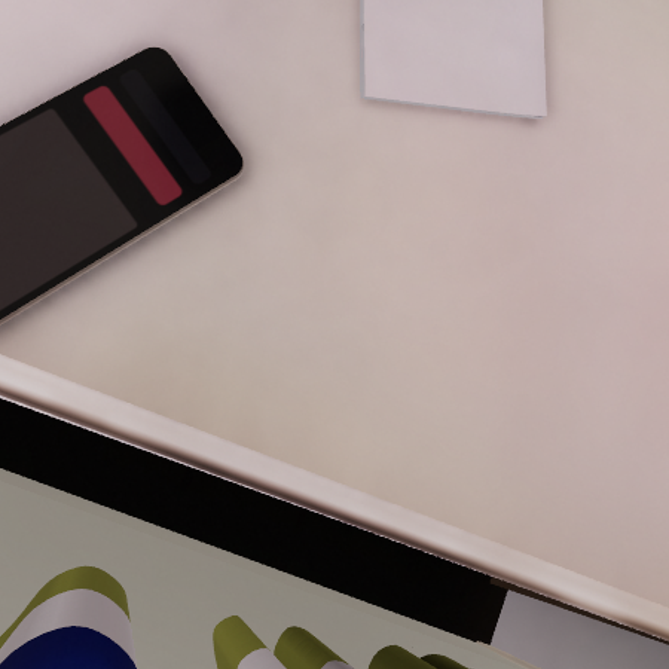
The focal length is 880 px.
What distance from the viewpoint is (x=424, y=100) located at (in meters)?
0.468

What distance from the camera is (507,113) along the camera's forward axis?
1.578ft

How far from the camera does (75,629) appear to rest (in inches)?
20.83

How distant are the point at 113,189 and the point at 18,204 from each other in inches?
1.62

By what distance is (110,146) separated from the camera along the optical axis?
421mm

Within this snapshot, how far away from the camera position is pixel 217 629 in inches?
34.40

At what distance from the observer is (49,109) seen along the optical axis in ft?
1.368

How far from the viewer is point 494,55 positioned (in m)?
0.482

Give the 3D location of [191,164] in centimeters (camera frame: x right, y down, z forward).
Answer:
(-6.8, -8.2, 42.9)

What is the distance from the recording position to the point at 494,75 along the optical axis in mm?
480

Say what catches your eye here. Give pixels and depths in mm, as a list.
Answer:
- black phone (82, 143): 418 mm

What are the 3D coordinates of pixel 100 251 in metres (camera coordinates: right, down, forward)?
(-0.106, -0.038, 0.414)
